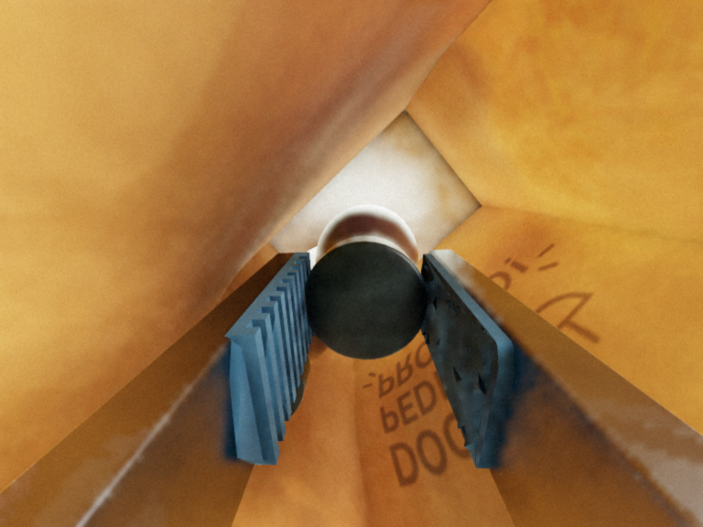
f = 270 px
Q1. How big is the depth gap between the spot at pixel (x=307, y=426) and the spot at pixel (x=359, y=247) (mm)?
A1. It's 57 mm deeper.

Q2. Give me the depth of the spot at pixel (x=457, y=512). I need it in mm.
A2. 111 mm from the camera.

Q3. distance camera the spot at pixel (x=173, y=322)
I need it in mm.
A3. The depth is 80 mm.

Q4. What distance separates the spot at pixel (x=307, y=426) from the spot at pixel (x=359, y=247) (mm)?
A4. Best guess: 99 mm.

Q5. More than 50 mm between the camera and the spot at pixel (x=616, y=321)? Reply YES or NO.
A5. YES.

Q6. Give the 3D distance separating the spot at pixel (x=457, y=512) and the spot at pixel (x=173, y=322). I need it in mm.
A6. I'd say 134 mm.

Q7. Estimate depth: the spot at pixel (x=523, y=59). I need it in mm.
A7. Its depth is about 101 mm.

